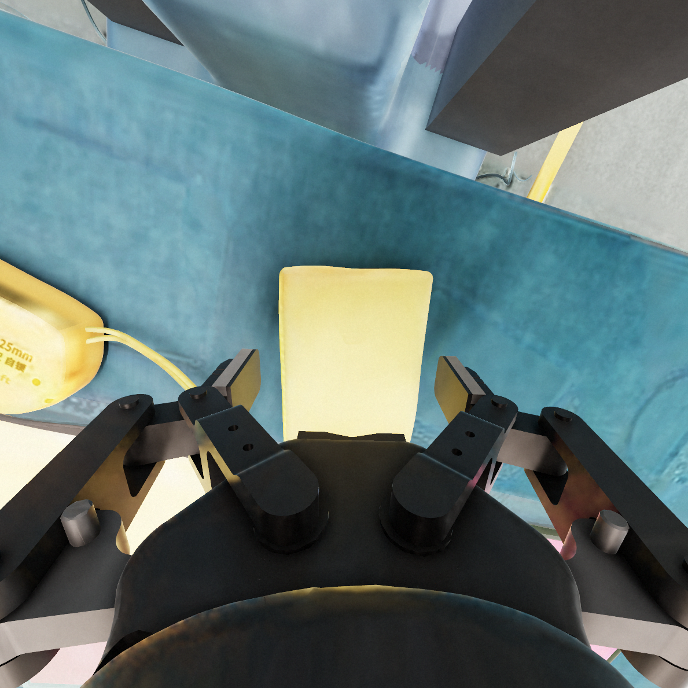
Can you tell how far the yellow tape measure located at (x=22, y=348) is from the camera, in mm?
151 mm or so.
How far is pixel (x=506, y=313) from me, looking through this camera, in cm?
Around 17.0 cm.
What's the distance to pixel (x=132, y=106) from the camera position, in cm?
Estimated at 13.6 cm.
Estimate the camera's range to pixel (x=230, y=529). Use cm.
The depth is 6.2 cm.
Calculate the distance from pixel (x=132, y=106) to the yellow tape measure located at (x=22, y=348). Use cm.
Looks like 12.2 cm.
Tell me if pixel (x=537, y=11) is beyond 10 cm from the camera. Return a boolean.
True
